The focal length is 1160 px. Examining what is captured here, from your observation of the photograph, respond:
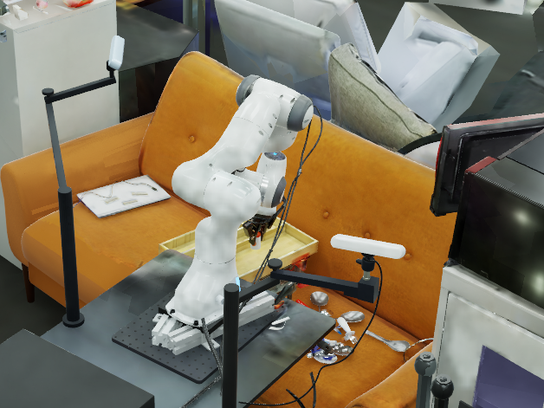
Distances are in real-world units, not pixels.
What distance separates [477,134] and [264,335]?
0.787 m

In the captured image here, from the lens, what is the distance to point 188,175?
299.9cm

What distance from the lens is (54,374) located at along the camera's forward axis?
2848 mm

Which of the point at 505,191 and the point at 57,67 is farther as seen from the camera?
the point at 57,67

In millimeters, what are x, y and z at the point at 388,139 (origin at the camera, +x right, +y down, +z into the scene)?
(405, -223, 4034)

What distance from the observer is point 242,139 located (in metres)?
3.000

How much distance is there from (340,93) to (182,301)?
1416mm

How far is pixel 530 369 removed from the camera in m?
2.820

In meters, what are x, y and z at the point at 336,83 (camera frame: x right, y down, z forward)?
(0.238, -0.444, 4.272)

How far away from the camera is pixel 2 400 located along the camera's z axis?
2.760 meters

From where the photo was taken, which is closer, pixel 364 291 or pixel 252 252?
pixel 364 291

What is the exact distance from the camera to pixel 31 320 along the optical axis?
4385 mm

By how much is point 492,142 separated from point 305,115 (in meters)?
0.501

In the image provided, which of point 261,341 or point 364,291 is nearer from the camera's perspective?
point 364,291

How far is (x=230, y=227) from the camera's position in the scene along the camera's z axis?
3001 mm

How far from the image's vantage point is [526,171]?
9.075 ft

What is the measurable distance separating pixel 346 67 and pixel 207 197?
4.571 feet

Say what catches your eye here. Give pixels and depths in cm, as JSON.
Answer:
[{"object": "metal spoon", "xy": [403, 347], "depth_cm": 363.2}]
